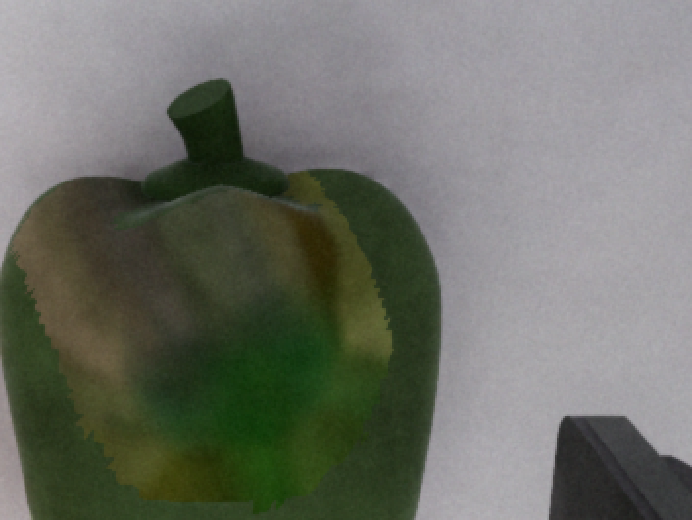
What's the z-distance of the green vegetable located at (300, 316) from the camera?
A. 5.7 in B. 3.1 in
A.
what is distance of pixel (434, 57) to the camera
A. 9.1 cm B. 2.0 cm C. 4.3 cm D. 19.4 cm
D.
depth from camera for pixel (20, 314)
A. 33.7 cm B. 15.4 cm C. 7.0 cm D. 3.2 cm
B.
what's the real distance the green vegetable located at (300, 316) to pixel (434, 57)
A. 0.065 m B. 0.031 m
A.
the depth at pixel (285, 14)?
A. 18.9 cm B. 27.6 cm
A.
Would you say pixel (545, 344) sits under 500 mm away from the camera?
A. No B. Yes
B.
